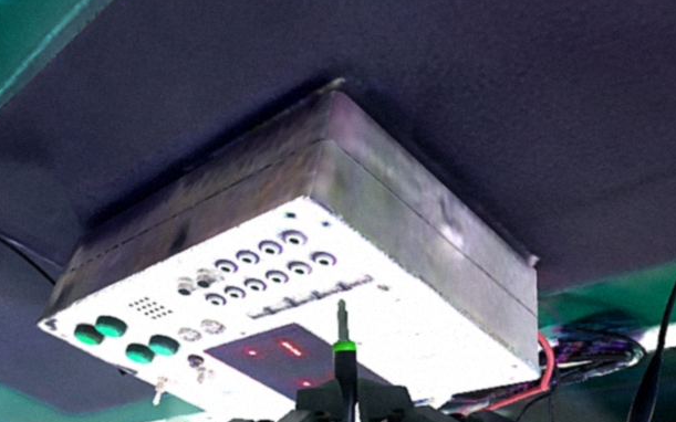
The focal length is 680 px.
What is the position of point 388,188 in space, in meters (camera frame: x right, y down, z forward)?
(0.022, -0.010, 0.294)

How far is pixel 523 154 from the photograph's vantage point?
0.319m

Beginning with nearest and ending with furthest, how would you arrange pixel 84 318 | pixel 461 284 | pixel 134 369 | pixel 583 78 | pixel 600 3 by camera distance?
pixel 600 3, pixel 583 78, pixel 461 284, pixel 84 318, pixel 134 369

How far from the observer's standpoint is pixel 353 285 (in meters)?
0.299

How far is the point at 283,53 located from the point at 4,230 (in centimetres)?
27.2

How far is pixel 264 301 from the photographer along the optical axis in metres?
0.324

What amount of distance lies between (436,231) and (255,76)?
0.109 metres

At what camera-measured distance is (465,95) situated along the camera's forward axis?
296 millimetres

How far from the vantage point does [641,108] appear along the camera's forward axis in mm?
287

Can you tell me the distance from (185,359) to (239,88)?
172 mm

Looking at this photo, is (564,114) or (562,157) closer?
(564,114)

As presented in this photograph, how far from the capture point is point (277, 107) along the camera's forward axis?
0.320 meters

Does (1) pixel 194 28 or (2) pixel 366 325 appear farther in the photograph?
(2) pixel 366 325

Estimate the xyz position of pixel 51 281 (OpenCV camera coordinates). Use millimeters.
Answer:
(-191, 47, 450)

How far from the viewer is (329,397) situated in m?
0.185

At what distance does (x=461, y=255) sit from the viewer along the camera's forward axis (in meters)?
0.322

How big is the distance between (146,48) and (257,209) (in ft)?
0.304
